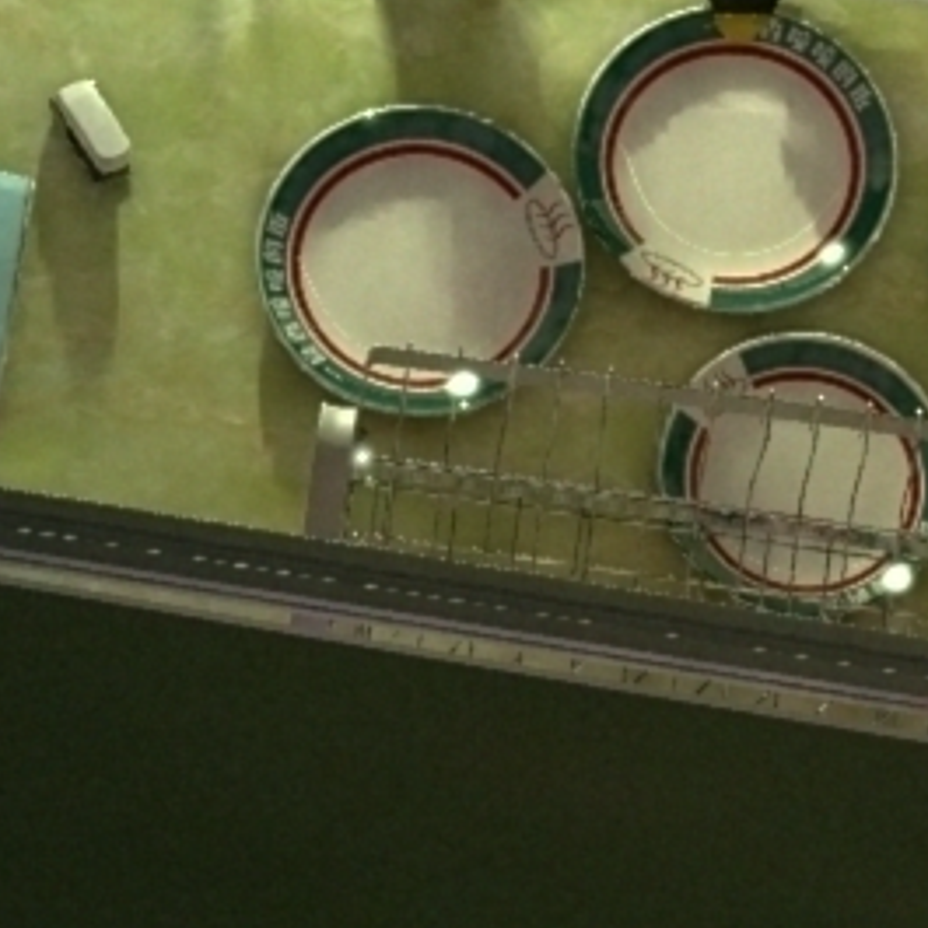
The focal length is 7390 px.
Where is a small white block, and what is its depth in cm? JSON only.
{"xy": [71, 106], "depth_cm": 448.9}
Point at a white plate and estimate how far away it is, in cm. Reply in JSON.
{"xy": [751, 138], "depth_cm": 455.7}
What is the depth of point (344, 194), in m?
4.52
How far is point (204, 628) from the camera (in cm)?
342.0
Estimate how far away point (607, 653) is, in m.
3.44
